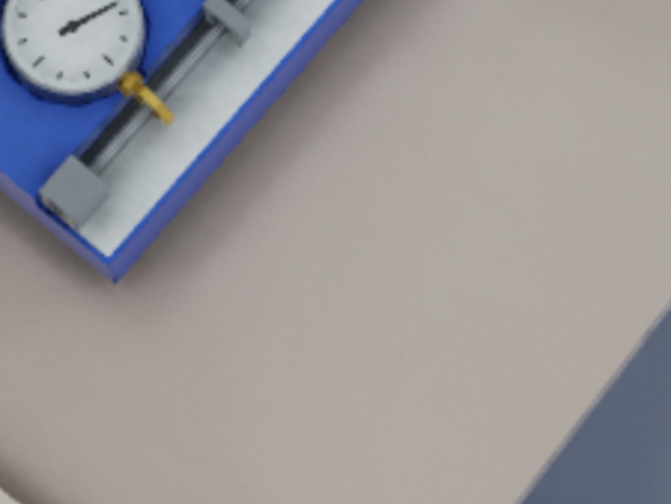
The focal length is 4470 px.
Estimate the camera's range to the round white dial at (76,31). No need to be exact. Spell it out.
one hundred forty-five centimetres
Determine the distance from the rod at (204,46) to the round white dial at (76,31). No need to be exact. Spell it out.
four centimetres
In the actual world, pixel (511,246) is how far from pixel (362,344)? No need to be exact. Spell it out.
six centimetres
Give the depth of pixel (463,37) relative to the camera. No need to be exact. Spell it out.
one hundred fifty centimetres
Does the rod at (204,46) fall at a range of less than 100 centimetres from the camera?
nope
